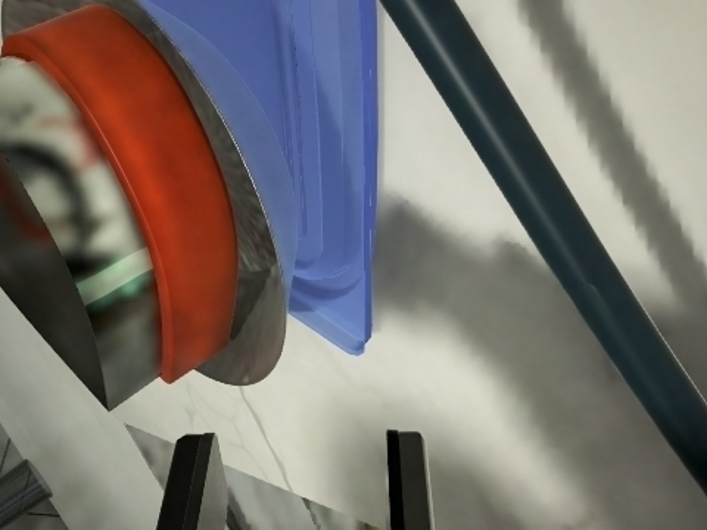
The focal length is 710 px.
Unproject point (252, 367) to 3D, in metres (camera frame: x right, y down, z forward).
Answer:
(-0.031, 0.031, 0.214)

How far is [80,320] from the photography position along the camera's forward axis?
221mm

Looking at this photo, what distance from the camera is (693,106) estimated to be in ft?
0.401

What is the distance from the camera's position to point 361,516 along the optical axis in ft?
1.000

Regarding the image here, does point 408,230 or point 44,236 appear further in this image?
point 44,236

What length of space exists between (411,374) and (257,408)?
0.126 metres

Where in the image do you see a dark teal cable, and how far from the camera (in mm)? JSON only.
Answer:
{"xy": [625, 315], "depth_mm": 103}

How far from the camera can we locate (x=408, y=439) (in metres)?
0.113

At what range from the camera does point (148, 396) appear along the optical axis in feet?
1.455

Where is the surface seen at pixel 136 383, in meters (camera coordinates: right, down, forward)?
(-0.063, 0.034, 0.205)

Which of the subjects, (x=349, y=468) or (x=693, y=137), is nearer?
(x=693, y=137)

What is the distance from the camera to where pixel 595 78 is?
0.132 metres

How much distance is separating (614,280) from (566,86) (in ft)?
0.167

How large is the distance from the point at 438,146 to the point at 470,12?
3.4 centimetres

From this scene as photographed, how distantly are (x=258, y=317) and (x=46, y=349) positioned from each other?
42.6 centimetres

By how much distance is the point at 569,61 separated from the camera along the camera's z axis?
134 millimetres

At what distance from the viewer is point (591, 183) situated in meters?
0.144

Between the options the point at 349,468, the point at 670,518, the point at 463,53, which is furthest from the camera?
the point at 349,468
